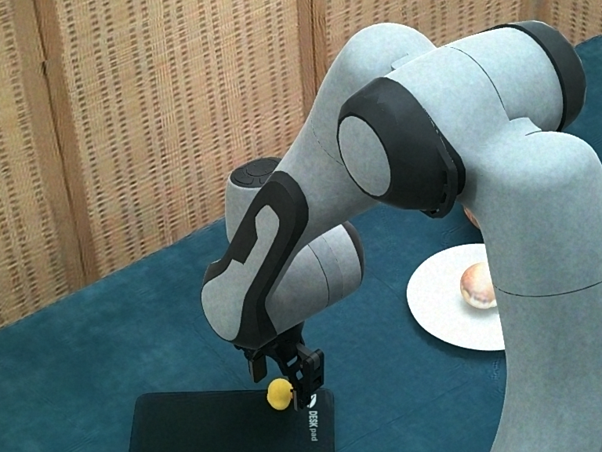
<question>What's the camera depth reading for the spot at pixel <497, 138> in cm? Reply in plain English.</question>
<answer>I'd estimate 105.3 cm.</answer>
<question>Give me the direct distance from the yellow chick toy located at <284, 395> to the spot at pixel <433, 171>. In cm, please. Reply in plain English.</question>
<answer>Around 69.4 cm.</answer>
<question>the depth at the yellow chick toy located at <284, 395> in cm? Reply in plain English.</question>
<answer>About 167.3 cm from the camera.</answer>
